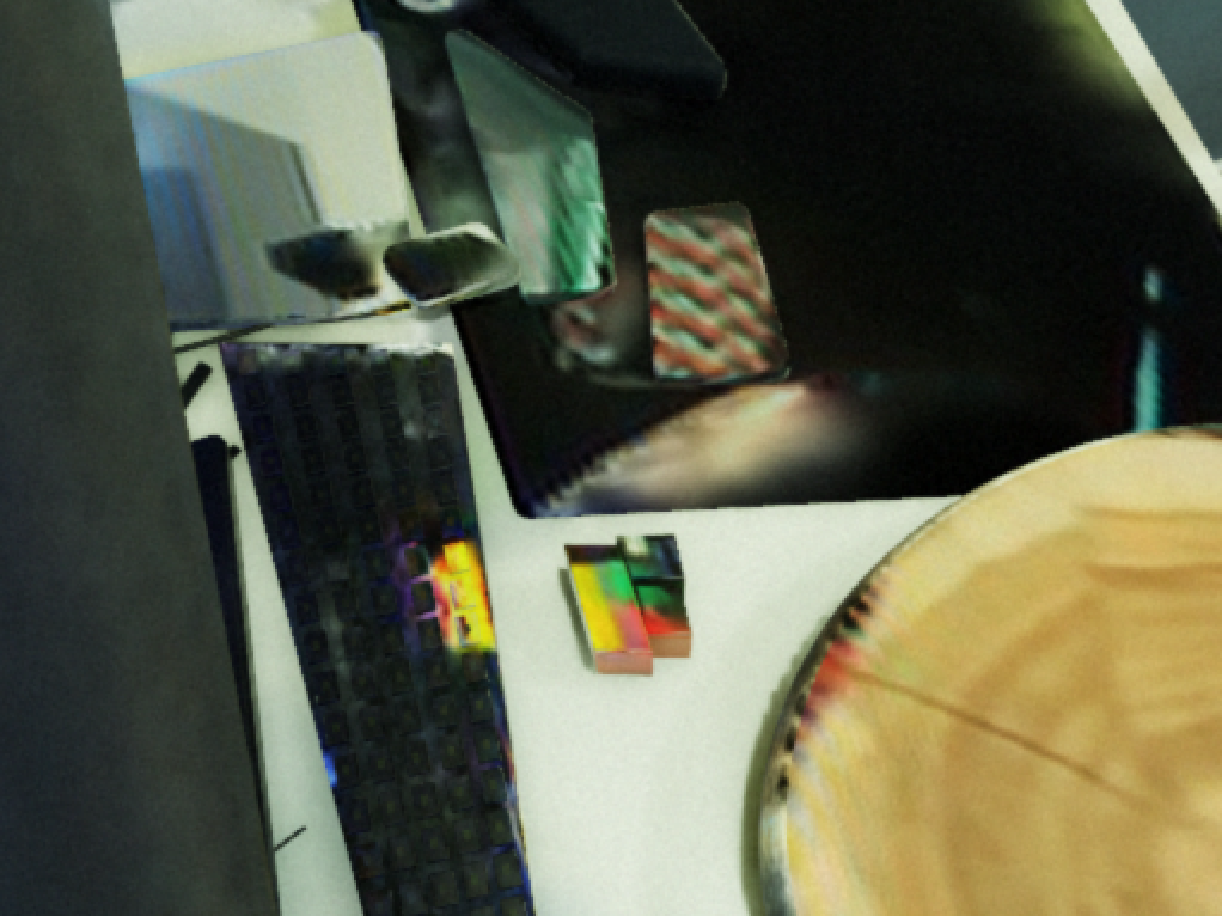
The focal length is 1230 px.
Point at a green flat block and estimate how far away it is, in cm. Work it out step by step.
Pixel: (548, 206)
Edge pixels: (485, 176), (595, 143)
Size in pixels = sqrt((595 - 485)**2 + (176 - 143)**2) = 115 px
True size ~ 6.4 cm
Distance = focal length * true size / size in pixels = 1230 * 6.4 / 115 = 68.5 cm
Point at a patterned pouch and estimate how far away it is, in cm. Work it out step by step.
Pixel: (713, 340)
Edge pixels: (648, 300), (772, 292)
Size in pixels = sqrt((772 - 648)**2 + (300 - 292)**2) = 124 px
True size ~ 6.4 cm
Distance = focal length * true size / size in pixels = 1230 * 6.4 / 124 = 63.5 cm
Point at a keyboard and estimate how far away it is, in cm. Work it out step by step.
Pixel: (419, 699)
Edge pixels: (315, 724), (504, 697)
Size in pixels = sqrt((504 - 315)**2 + (724 - 697)**2) = 191 px
True size ~ 8.6 cm
Distance = focal length * true size / size in pixels = 1230 * 8.6 / 191 = 55.4 cm
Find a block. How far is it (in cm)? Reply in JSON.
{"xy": [666, 613], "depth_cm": 54.6}
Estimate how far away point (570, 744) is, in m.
0.561
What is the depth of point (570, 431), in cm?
62.6
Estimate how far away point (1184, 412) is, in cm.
60.8
